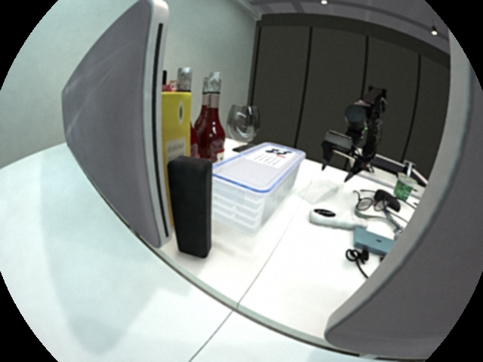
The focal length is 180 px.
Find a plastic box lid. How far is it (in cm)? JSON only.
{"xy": [250, 175], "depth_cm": 30.4}
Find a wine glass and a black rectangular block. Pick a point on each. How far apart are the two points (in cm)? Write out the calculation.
Wine glass: pixel (243, 118), depth ~ 44.8 cm
Black rectangular block: pixel (183, 199), depth ~ 20.9 cm
Gap across the image ~ 20.1 cm
Depth gap = 44.8 - 20.9 = 23.9 cm
Straight-line distance = sqrt(gap across the image**2 + depth gap**2) = sqrt(20.1**2 + 23.9**2) = 31.2 cm
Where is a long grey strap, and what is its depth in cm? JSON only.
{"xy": [387, 214], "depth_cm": 40.1}
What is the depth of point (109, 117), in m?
0.179
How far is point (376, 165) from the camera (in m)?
0.878
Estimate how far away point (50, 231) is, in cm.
20.9
